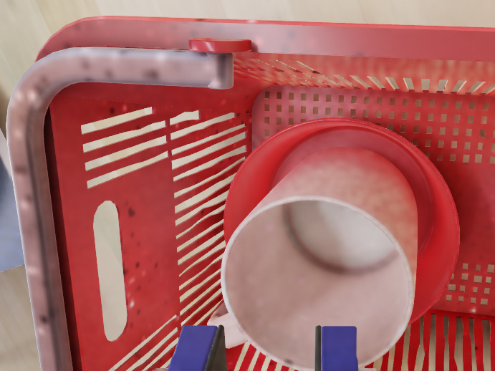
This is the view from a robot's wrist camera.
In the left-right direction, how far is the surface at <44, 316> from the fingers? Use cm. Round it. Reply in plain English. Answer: Compared with the fingertips, the surface at <44, 316> sits off to the side by 8 cm left.
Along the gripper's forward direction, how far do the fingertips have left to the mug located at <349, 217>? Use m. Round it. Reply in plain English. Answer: For the fingertips to be even with the mug located at <349, 217>, the arm must advance 0.15 m.
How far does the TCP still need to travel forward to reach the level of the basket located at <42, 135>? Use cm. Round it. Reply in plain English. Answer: The fingertips would draw even with the basket located at <42, 135> after a forward move of 4 cm.
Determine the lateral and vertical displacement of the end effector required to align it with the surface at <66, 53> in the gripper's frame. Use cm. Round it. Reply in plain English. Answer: To line the gripper up with the surface at <66, 53> in its own frame, it should move 6 cm left and 8 cm up.
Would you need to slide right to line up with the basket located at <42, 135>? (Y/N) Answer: N
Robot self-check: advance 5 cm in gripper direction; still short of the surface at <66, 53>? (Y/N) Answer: N
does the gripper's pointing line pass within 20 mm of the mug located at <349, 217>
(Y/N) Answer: N
